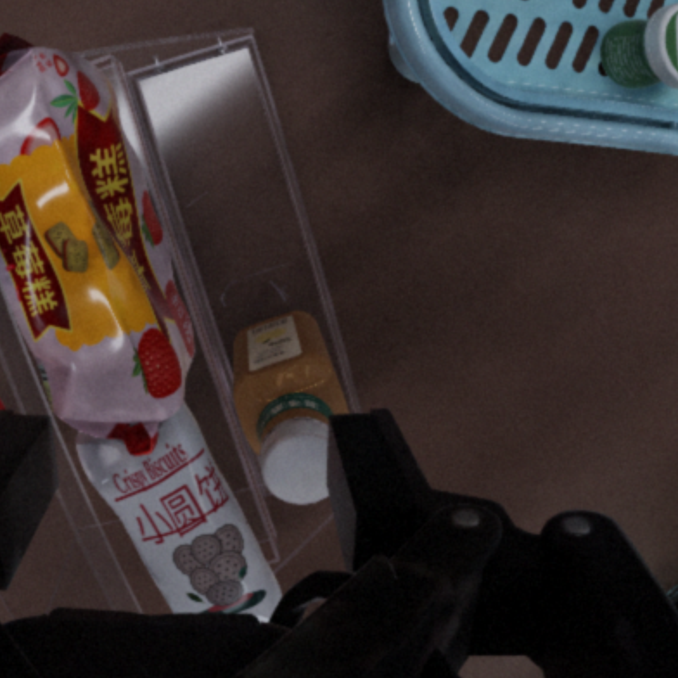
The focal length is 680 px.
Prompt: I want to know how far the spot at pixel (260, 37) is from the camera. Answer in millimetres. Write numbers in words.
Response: four hundred three millimetres

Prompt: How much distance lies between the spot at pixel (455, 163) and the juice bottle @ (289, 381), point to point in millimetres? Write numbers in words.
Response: one hundred ninety-nine millimetres

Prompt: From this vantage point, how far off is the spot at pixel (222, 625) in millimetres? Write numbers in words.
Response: eighty-seven millimetres

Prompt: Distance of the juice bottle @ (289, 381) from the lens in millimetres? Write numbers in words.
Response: three hundred fifty-two millimetres

